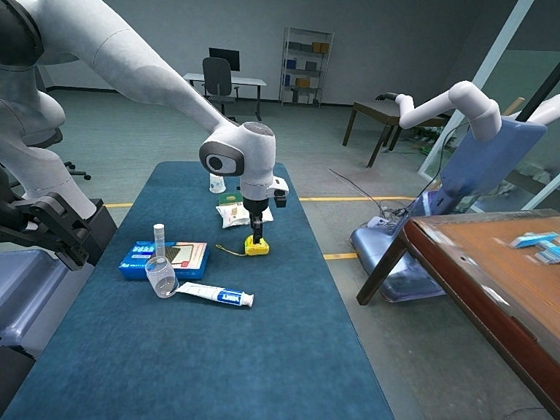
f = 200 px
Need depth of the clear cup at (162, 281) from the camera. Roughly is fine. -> 49 centimetres
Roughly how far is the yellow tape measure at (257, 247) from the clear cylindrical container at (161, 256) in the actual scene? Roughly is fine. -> 28 centimetres
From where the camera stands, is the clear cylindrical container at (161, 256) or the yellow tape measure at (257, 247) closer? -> the clear cylindrical container
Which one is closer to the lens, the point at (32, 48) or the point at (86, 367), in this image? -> the point at (32, 48)
